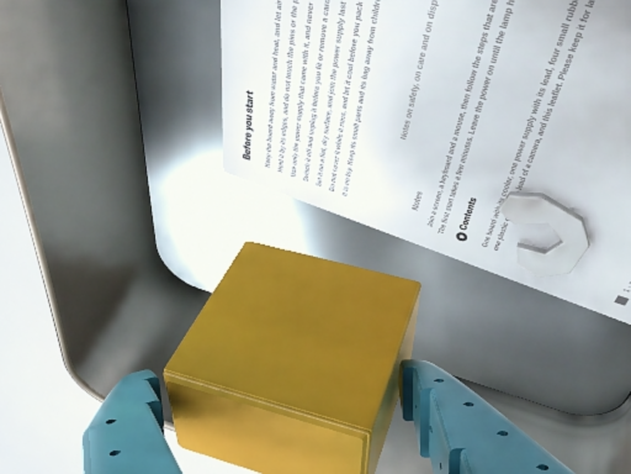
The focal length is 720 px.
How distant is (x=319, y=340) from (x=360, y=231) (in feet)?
0.299

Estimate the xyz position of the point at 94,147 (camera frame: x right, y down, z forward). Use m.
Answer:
(-0.064, -0.026, 0.208)

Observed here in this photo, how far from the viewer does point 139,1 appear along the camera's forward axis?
20.1cm

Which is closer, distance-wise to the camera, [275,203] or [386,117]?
[386,117]

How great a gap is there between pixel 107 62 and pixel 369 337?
11.7 cm

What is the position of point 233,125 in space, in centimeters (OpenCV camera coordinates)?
(-2.4, -3.3, 21.5)

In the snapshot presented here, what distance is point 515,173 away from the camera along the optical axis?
0.624 feet

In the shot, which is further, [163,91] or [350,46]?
[163,91]

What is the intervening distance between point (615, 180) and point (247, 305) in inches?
3.93

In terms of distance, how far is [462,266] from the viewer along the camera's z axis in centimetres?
21.9

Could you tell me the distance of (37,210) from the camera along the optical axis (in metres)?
0.189

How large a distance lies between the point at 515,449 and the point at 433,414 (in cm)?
2.0

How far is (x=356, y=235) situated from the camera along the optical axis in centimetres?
22.7

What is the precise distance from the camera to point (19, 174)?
175 mm

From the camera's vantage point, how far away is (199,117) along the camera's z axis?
22.0 centimetres

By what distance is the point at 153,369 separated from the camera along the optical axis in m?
0.246

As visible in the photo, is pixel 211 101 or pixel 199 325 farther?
pixel 211 101
